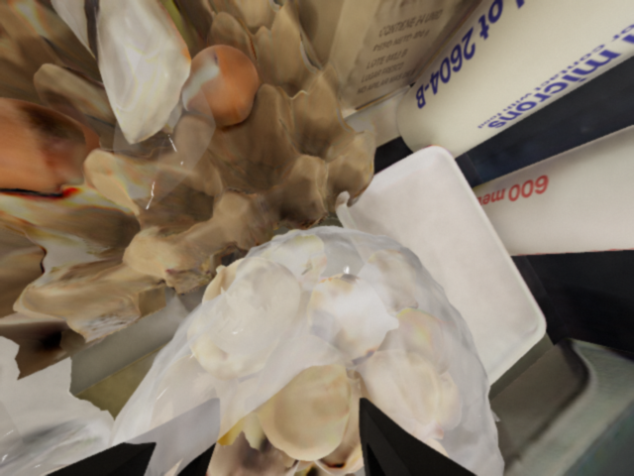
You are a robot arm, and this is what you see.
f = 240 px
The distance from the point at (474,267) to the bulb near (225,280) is 23.5 cm.
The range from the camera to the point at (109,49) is 11.7 cm.
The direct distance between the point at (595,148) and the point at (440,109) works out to 10.7 cm.
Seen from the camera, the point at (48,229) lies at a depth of 12.5 cm.
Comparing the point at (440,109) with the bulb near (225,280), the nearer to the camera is the bulb near (225,280).
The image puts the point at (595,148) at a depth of 16.1 cm.
